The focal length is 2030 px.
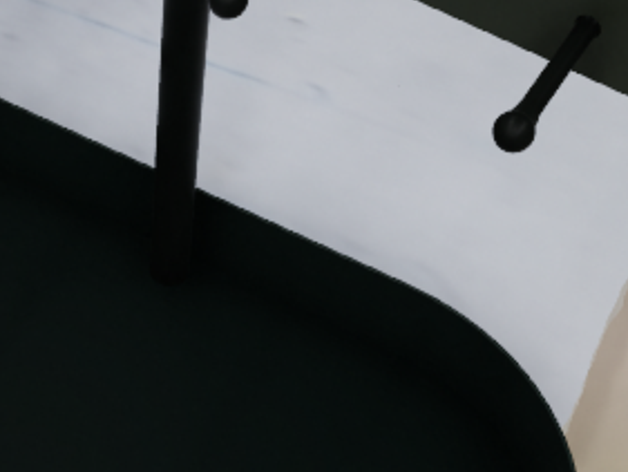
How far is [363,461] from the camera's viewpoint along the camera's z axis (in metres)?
0.570

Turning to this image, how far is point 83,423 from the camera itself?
0.567 m

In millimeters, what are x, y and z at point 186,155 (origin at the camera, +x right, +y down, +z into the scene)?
(-35, -22, 552)

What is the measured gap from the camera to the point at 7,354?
0.579 metres

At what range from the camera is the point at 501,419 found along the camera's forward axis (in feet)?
1.897

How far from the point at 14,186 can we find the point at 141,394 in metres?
0.088

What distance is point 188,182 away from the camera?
563 mm

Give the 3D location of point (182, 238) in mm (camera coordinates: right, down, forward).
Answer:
(-38, 1, 584)

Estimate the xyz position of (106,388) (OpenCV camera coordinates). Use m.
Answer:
(-0.059, 0.043, 0.576)

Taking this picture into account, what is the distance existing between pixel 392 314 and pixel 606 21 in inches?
6.84

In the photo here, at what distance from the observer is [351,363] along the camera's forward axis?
593 millimetres

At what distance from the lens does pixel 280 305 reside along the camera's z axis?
0.604m

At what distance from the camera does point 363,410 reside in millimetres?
582

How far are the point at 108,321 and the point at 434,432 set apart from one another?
0.328ft

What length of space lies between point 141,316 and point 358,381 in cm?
6.6

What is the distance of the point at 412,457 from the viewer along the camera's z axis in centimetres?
57.3

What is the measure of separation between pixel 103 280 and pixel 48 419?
0.176 ft
